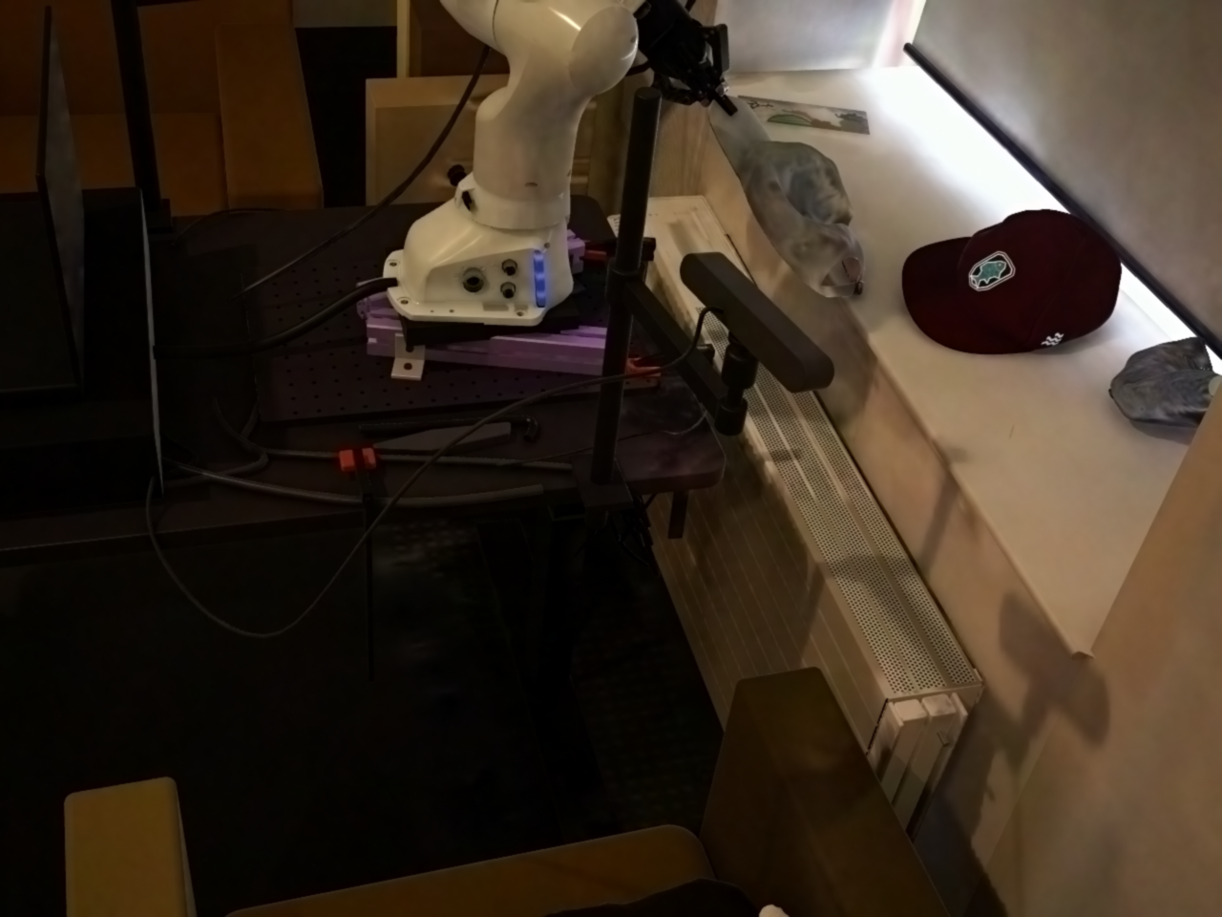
**How wide should I open the fingers to get around the red cap at (x=987, y=278), in m? Tell me briefly.**
Probably around 0.17 metres.

**How long is the red cap at (x=987, y=278) at its longest point, in m? Tell me briefly.**
Estimated 0.27 metres.

